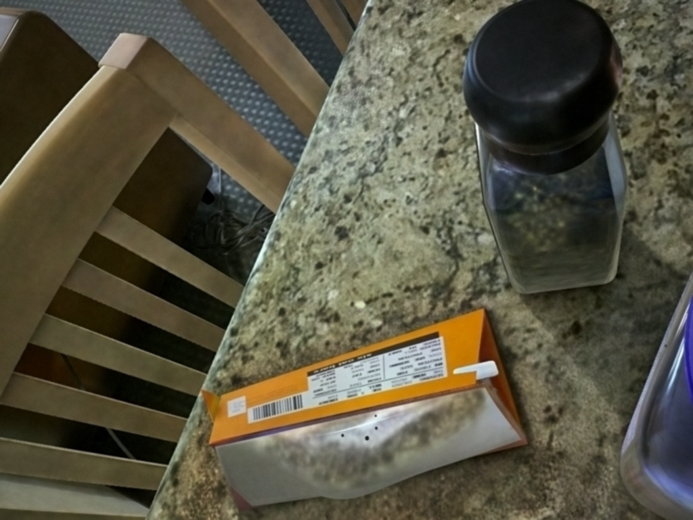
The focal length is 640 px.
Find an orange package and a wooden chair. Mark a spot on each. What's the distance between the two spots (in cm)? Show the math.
Orange package: pixel (301, 439), depth ≈ 31.8 cm
Wooden chair: pixel (126, 91), depth ≈ 43.7 cm
Gap in the image plane ≈ 24.0 cm
Depth gap = 43.7 - 31.8 = 11.9 cm
Straight-line distance = sqrt(gap in the image plane^2 + depth gap^2) = sqrt(24.0^2 + 11.9^2) = 26.8 cm
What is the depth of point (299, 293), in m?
0.407
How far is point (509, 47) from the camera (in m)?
0.212
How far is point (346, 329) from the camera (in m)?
0.388
